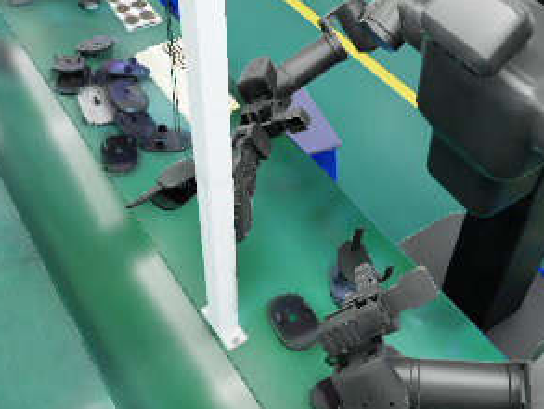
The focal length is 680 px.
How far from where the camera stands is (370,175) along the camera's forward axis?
2631 millimetres

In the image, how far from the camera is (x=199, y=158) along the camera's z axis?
0.961 meters

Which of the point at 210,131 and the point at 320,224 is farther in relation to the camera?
the point at 320,224

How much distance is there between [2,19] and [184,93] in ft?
2.222

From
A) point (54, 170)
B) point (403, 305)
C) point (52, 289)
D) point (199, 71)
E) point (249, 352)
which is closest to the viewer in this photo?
point (199, 71)

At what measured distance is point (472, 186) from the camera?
4.030 feet

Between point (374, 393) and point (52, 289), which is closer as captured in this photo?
point (374, 393)

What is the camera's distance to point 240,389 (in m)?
1.216

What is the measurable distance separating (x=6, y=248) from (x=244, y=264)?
49.5 cm

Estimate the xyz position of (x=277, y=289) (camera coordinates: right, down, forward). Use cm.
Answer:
(1.2, 16.8, 135.6)

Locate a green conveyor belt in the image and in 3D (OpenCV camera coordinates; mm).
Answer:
(67, 192), at (-460, -28, 1534)

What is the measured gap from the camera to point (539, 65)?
3.338ft

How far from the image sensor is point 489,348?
4.163ft

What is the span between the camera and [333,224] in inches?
57.96

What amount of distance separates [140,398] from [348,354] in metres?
0.447

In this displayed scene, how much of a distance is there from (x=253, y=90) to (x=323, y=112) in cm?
139.8

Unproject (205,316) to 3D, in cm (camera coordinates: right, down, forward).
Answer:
(-12.8, 21.5, 131.1)

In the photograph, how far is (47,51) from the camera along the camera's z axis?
1.893 meters
